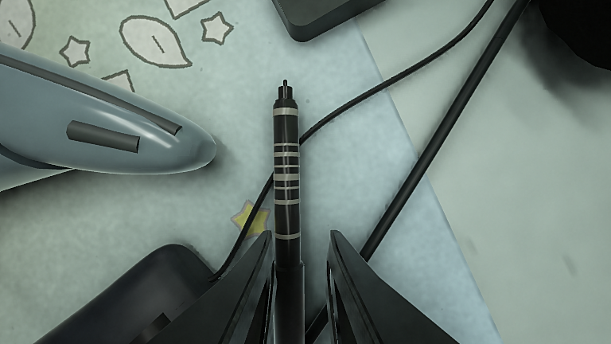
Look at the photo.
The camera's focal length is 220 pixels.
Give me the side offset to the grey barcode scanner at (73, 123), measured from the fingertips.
Left 8 centimetres

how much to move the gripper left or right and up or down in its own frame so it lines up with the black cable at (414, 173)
Right 6 centimetres, then up 2 centimetres

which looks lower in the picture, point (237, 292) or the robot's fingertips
Point (237, 292)

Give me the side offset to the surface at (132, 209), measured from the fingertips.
Left 9 centimetres

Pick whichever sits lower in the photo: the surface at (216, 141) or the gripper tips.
The gripper tips

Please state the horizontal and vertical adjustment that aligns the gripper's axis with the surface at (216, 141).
Left 4 centimetres, then up 3 centimetres

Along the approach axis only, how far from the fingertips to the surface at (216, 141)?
5 centimetres

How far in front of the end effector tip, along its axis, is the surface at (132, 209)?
3 centimetres

